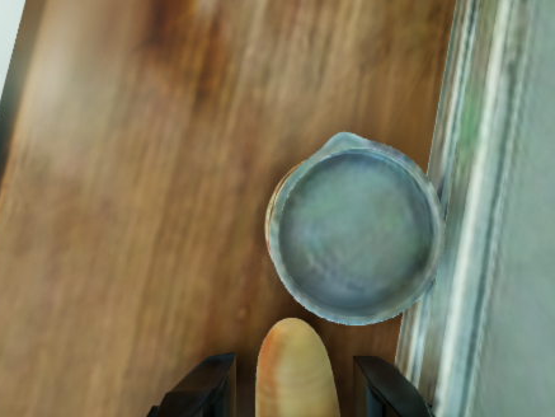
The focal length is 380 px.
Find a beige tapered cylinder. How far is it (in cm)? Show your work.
Position in the image: (288, 347)
Edge pixels: (256, 376), (333, 376)
Apparent span = 333 - 256 = 77 px
Physical span: about 2.9 cm
Depth = focal length * physical span / apparent span = 380 * 2.9 / 77 = 14.3 cm
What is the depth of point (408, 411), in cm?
11.1
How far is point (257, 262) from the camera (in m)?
0.16
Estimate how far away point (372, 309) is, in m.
0.14
